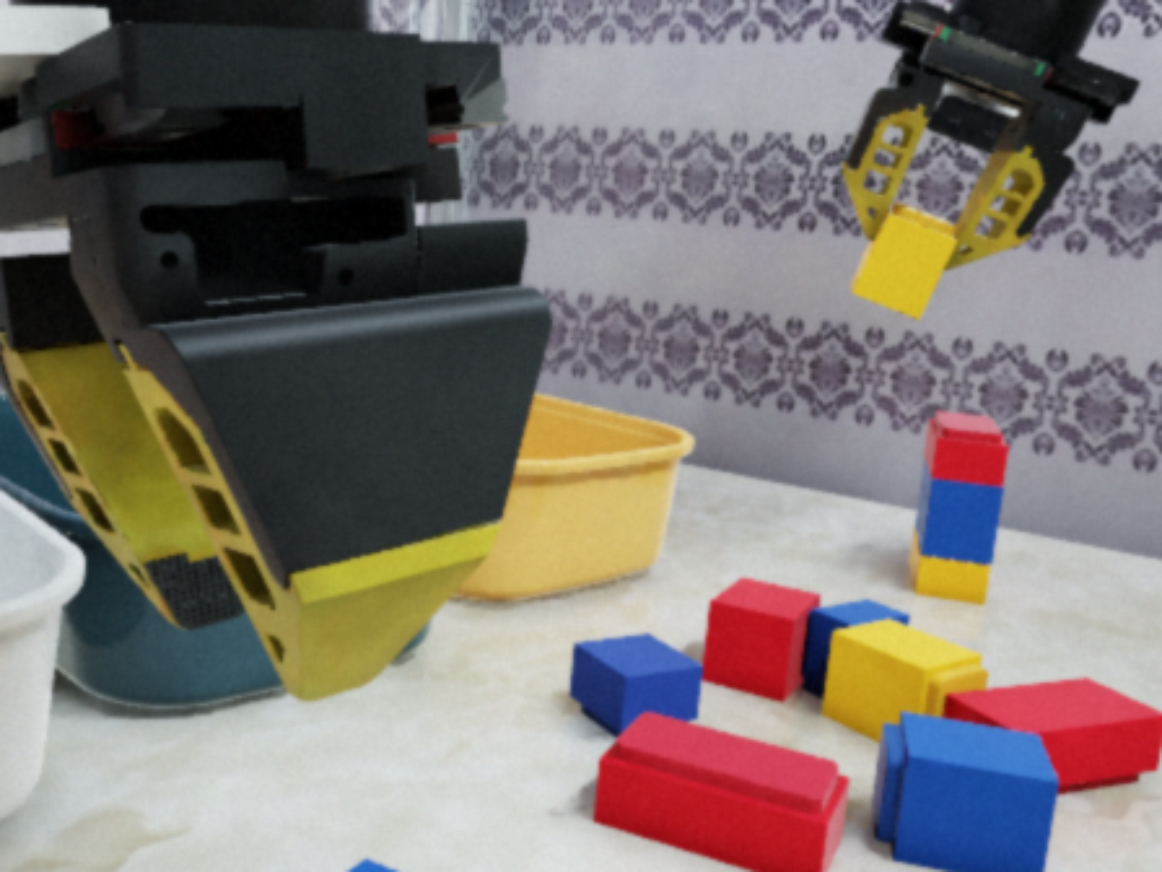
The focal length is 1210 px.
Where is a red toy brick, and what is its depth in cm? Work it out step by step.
Position in the image: (763, 800)
Endpoints: (602, 757), (842, 831)
Apparent span = √((842 − 602)² + (831 − 757)²) = 251 px
Real span ≈ 6.8 cm
Depth = focal length × real span / apparent span = 1210 × 6.8 / 251 = 32.8 cm
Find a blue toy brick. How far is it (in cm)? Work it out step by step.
Position in the image: (984, 831)
Endpoints: (951, 871), (976, 724)
Apparent span = √((976 − 951)² + (871 − 724)²) = 149 px
Real span ≈ 4.3 cm
Depth = focal length × real span / apparent span = 1210 × 4.3 / 149 = 34.9 cm
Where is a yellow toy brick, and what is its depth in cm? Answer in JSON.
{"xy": [901, 676], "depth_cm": 40.1}
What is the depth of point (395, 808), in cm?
34.3
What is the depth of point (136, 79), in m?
0.143
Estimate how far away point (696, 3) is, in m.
0.905
